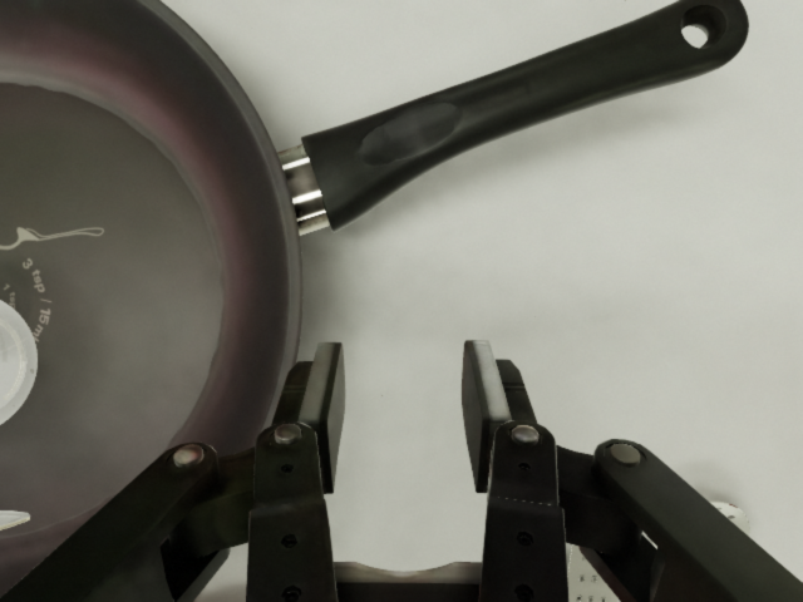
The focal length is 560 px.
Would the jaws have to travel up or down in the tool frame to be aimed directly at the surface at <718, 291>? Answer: down
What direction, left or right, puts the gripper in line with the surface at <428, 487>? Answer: right
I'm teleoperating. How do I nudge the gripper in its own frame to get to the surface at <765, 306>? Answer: right by 0.196m, down by 0.049m and forward by 0.135m
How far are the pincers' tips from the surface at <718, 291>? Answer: ~0.223m
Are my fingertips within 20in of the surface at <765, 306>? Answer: yes
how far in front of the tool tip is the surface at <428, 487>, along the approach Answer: ~0.077m
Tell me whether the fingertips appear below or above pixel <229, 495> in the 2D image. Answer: above
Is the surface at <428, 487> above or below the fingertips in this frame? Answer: below
